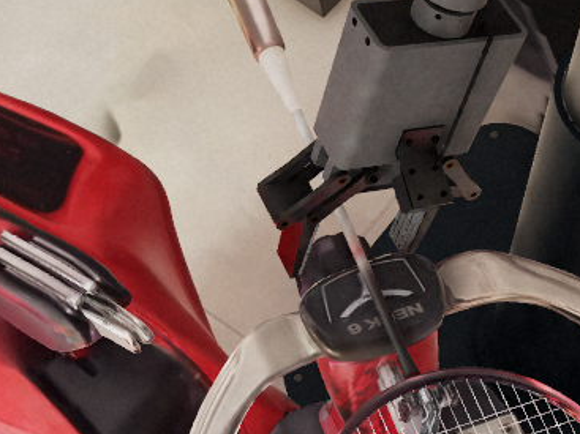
distance from camera to the spot at [82, 267] ... 0.859 m
depth of the spot at [136, 291] ... 1.014 m
the spot at [422, 198]–the spot at [82, 267] distance ... 0.245 m
